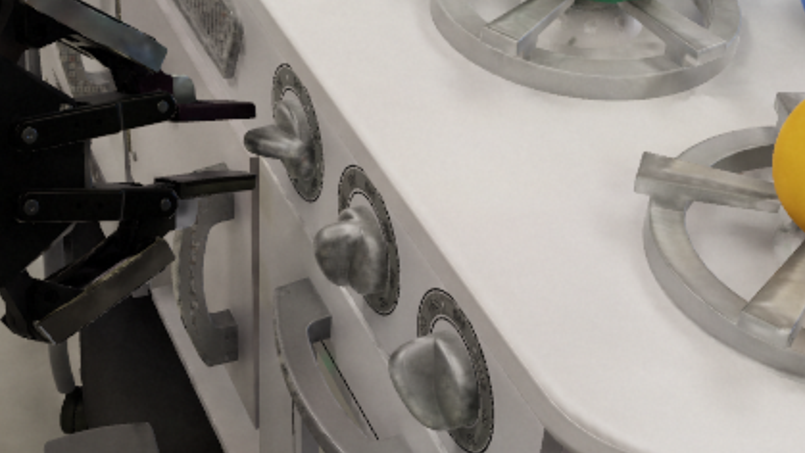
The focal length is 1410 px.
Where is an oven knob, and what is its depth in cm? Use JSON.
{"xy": [283, 139], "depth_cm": 57.5}
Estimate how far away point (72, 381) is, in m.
1.494
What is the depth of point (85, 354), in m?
0.993
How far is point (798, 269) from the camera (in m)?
0.444
